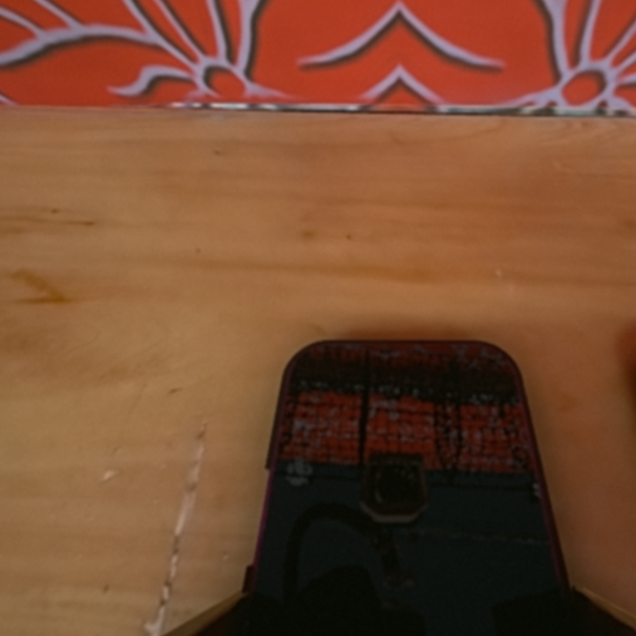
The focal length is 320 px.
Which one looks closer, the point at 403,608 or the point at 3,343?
the point at 403,608

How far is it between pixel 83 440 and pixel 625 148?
26.9cm

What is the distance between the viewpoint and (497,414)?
78 mm

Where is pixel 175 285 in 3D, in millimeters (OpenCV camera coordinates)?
(-50, -10, 155)

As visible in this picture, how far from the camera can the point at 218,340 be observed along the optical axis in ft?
0.438

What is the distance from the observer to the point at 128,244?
177 millimetres

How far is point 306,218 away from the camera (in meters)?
0.162

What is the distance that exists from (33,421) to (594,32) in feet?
1.032

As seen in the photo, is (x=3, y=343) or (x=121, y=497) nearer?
(x=121, y=497)

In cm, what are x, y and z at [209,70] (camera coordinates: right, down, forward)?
(-5.5, -15.1, 25.1)

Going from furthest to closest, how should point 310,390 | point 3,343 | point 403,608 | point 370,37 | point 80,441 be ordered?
point 370,37 → point 3,343 → point 80,441 → point 310,390 → point 403,608

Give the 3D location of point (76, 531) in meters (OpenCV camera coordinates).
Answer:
(-0.064, 0.064, 0.107)

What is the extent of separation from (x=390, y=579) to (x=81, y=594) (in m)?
0.084

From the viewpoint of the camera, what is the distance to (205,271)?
0.156m

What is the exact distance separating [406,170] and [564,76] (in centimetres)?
12.9

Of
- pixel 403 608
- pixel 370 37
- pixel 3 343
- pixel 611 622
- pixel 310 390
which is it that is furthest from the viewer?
pixel 370 37

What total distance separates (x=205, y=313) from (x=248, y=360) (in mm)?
30

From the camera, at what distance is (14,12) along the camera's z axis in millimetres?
261

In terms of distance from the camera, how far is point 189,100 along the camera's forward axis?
273 millimetres

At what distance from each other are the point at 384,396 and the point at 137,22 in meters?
0.267

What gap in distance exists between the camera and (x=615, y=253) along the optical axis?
0.358ft

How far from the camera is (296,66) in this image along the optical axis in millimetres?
231

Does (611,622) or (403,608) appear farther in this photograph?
(403,608)
